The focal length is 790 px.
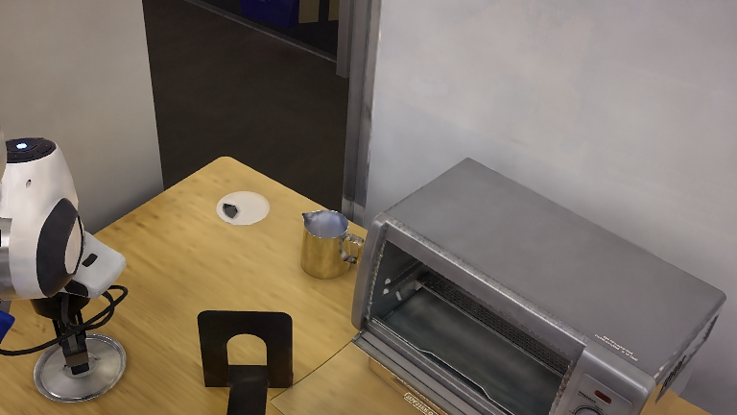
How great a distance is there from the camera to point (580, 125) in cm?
123.6

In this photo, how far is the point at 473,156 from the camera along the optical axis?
139.1 cm

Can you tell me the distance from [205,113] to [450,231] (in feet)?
6.960

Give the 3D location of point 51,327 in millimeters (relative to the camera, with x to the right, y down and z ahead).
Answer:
(-458, 172, 1138)

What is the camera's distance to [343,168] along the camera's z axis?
2722 millimetres

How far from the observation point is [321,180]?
266.1cm

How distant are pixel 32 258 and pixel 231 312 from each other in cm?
26.5

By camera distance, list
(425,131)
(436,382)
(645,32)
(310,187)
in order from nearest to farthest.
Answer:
(436,382), (645,32), (425,131), (310,187)

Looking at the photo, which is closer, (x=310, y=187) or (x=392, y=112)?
(x=392, y=112)

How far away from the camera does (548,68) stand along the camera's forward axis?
4.012 feet

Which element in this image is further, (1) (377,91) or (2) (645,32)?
(1) (377,91)

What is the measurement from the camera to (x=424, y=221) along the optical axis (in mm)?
991

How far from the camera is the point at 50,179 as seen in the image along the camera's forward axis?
840 mm

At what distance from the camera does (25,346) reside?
43.65 inches

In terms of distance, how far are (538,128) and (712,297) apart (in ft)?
1.498

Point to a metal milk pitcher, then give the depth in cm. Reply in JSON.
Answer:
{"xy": [328, 259], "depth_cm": 122.1}

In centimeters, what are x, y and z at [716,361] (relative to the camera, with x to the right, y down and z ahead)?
(56.8, 25.1, 128.7)

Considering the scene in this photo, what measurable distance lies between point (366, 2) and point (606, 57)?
1.406 ft

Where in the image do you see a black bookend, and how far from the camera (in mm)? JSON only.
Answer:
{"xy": [251, 378], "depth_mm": 1086}
